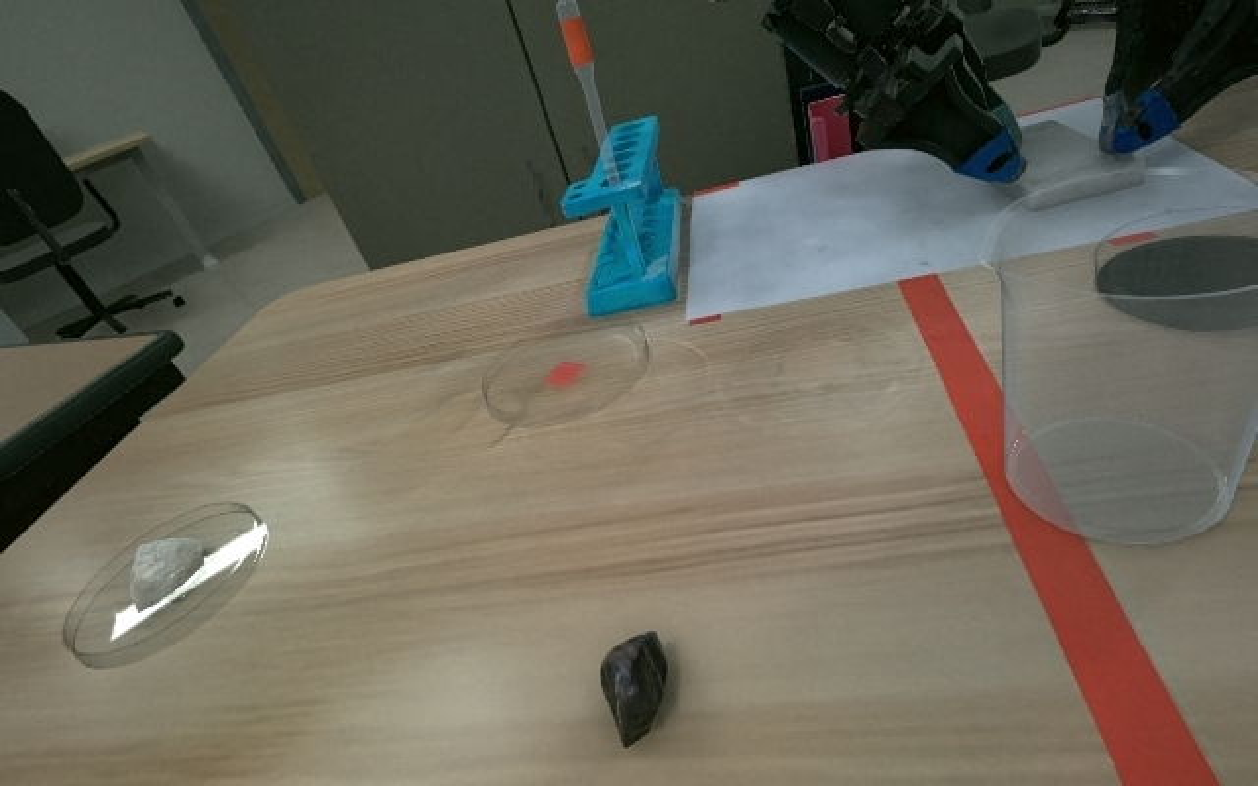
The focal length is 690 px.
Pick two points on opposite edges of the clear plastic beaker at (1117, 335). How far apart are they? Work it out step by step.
True size ~ 11.5 cm
Edge pixels: (1117, 171), (1117, 541)
Apparent size = 541 - 171 = 370 px
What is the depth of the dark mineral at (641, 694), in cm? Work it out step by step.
True size ~ 2.6 cm
Edge pixels: (623, 640), (652, 726)
Apparent size = sqrt((652 - 623)**2 + (726 - 640)**2) = 91 px
Distance = focal length * true size / apparent size = 690 * 2.6 / 91 = 19.7 cm
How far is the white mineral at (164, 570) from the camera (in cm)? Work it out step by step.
True size ~ 2.6 cm
Edge pixels: (146, 544), (177, 589)
Apparent size = sqrt((177 - 146)**2 + (589 - 544)**2) = 55 px
Distance = focal length * true size / apparent size = 690 * 2.6 / 55 = 32.6 cm
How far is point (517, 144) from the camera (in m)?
1.175
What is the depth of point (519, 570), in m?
0.280
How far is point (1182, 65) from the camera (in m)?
0.359
